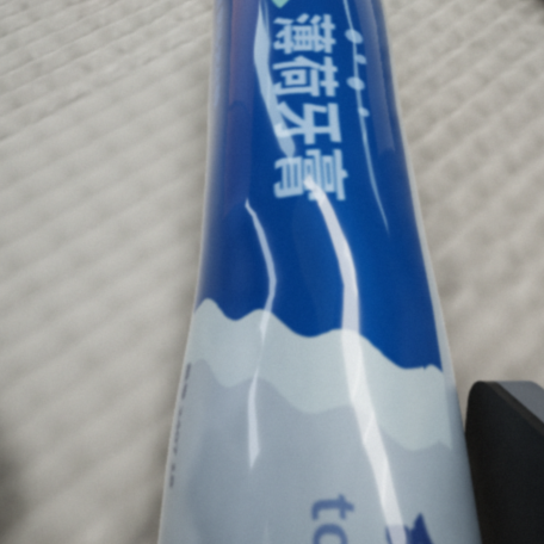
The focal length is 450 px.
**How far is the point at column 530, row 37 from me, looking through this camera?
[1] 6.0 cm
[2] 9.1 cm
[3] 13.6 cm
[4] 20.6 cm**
3

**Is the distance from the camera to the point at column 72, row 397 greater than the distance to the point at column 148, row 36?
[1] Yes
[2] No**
2

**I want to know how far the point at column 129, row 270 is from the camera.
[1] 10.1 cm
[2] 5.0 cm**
1

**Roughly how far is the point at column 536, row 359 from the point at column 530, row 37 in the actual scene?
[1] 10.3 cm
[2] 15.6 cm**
1

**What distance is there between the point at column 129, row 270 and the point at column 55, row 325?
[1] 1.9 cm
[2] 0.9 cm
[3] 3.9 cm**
1

